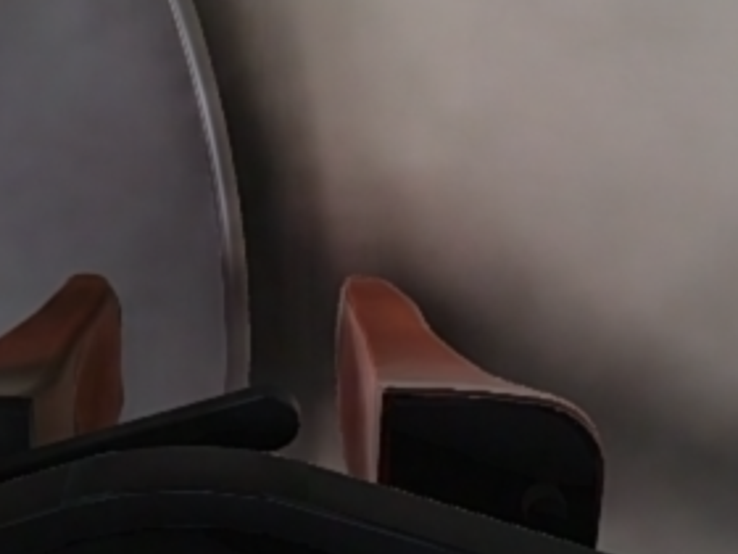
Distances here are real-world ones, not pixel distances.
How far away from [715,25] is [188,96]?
95 mm

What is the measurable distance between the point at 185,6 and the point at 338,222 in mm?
43

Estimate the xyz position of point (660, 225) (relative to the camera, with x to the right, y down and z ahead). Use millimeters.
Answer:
(39, -7, 184)

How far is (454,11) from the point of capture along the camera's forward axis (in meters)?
0.19

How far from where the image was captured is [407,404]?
5.71 inches

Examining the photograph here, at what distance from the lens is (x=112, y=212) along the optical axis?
25.3 cm

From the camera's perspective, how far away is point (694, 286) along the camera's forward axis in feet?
0.60

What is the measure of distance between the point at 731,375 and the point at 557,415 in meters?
0.05

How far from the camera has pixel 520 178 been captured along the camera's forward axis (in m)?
0.20

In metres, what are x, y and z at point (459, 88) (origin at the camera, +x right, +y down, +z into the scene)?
(0.013, -0.027, 0.197)

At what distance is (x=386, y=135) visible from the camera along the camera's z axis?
0.684 ft

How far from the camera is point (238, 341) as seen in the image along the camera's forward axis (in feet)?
0.71

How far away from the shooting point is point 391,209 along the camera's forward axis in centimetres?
21.2

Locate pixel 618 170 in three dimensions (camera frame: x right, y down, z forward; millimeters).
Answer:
(33, -14, 185)

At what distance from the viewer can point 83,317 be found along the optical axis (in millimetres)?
188
